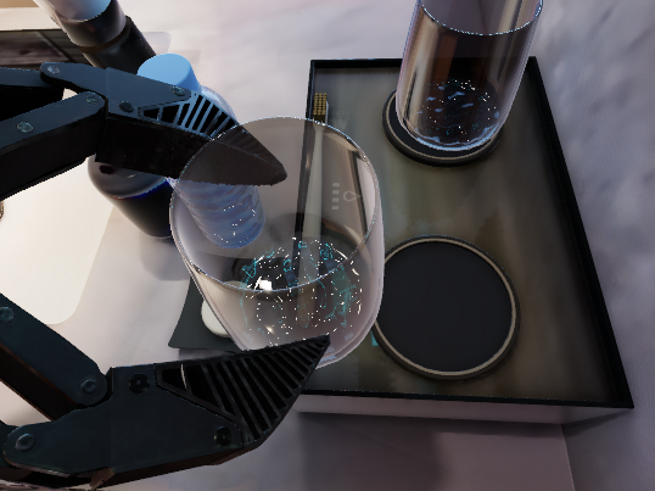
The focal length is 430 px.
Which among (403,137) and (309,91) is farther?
(309,91)

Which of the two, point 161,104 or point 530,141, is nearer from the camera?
point 161,104

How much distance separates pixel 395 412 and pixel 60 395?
22.5 cm

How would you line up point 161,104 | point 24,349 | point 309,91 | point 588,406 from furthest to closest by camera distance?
point 309,91, point 588,406, point 161,104, point 24,349

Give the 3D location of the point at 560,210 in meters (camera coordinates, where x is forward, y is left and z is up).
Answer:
(0.282, -0.154, 0.024)

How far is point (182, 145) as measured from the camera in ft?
0.547

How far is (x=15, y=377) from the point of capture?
108mm

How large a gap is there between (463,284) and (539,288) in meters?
0.046

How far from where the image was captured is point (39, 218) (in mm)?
545

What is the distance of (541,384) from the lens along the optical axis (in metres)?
0.235

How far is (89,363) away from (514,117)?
1.049 ft

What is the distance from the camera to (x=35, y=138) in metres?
0.127

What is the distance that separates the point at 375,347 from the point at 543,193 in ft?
0.515

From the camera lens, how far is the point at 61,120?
5.25 inches

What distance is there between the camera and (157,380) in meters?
0.110

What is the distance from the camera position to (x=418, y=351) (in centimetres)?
24.2

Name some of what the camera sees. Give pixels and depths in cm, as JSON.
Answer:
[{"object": "stemless drinking glass", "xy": [295, 221], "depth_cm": 22.6}, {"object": "transparent glass", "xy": [449, 45], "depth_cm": 23.0}, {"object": "black coaster", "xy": [438, 334], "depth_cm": 24.5}]

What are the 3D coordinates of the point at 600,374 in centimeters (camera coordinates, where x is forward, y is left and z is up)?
(23.5, -14.8, -7.0)
